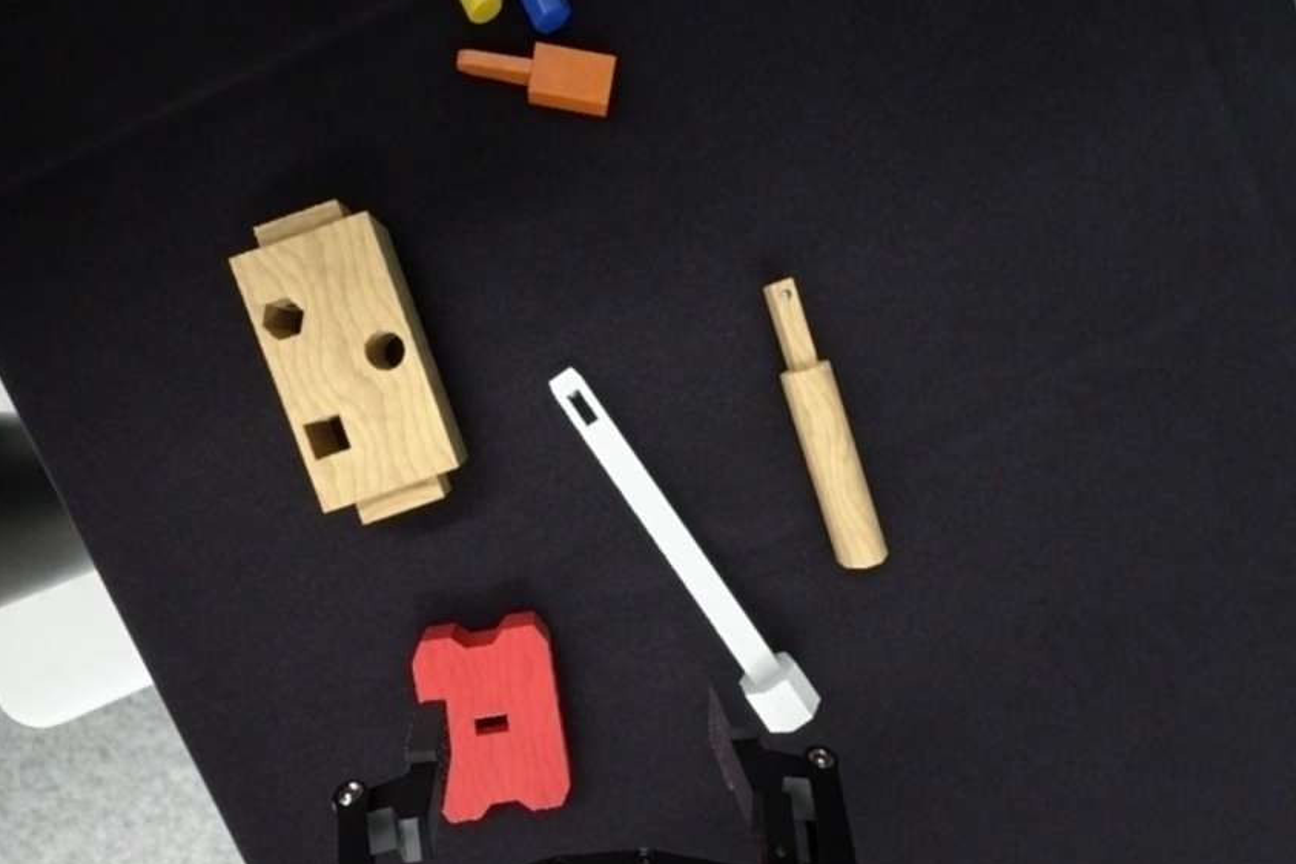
1. Length of the board (longest side)?
around 0.129 m
2. Could a parallel gripper set to 0.034 m close around the board? True or false?
false
3. Find the real distance, not the image one, between the hex peg at column 544, row 3 and the board at column 341, row 303.
0.149 m
4. What's the depth to the board?
Maybe 0.243 m.
